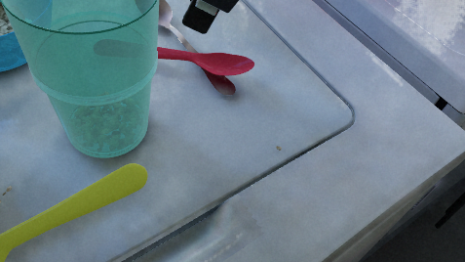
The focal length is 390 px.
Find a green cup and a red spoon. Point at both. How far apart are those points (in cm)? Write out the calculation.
Green cup: pixel (69, 21), depth: about 28.4 cm
Red spoon: pixel (222, 64), depth: about 39.7 cm
Gap in the image plane: about 10.4 cm
Depth gap = 39.7 - 28.4 = 11.3 cm
Straight-line distance = sqrt(gap in the image plane^2 + depth gap^2) = sqrt(10.4^2 + 11.3^2) = 15.4 cm
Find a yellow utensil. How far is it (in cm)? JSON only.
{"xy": [88, 201], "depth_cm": 28.6}
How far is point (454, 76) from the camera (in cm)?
46.4
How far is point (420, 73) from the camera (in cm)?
50.0
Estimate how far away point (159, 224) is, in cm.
29.4
